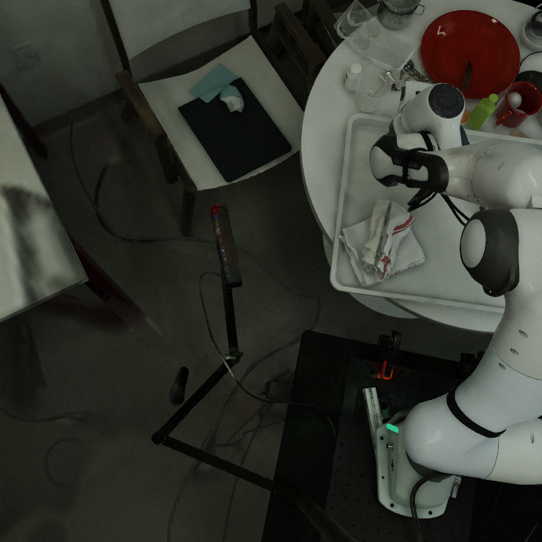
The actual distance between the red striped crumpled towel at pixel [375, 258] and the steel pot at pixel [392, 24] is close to 0.64m.
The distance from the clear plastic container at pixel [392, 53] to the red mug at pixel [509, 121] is 0.34m.
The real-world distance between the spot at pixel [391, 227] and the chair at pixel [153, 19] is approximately 0.96m.
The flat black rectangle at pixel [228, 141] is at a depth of 1.87m.
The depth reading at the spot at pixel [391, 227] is 1.39m.
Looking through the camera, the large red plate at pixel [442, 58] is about 1.62m away.
